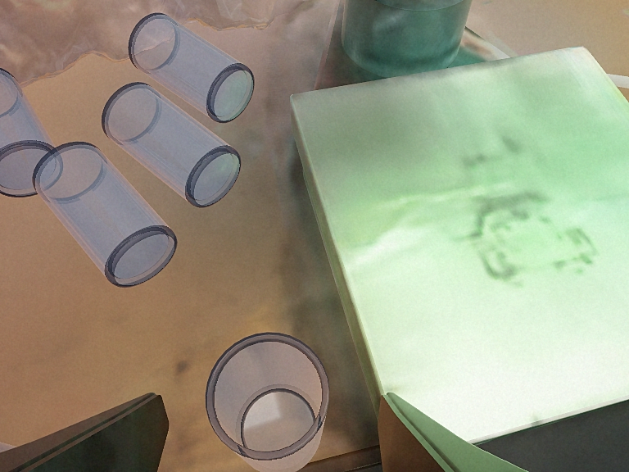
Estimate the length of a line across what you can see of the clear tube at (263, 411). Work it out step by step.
Real span ≈ 3.4 cm
Endpoints: (251, 466), (281, 333)
Span in pixels = √((281 − 251)² + (466 − 333)²) = 136 px
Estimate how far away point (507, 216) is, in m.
0.158
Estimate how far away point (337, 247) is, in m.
0.152
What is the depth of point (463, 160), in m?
0.170
